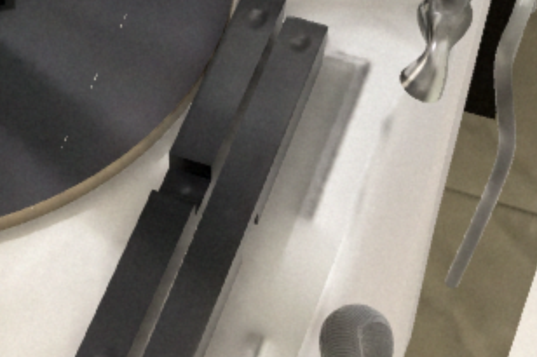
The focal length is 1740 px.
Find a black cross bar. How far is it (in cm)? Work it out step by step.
Position in the image: (246, 187)
Edge pixels: (202, 216), (247, 235)
Apparent size = sqrt((247 - 202)**2 + (235 - 216)**2) = 49 px
Actual size ~ 2.8 cm
Depth = focal length * actual size / apparent size = 1740 * 2.8 / 49 = 99.4 cm
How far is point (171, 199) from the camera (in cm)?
98.9
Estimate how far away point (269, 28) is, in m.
1.04
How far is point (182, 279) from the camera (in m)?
0.96
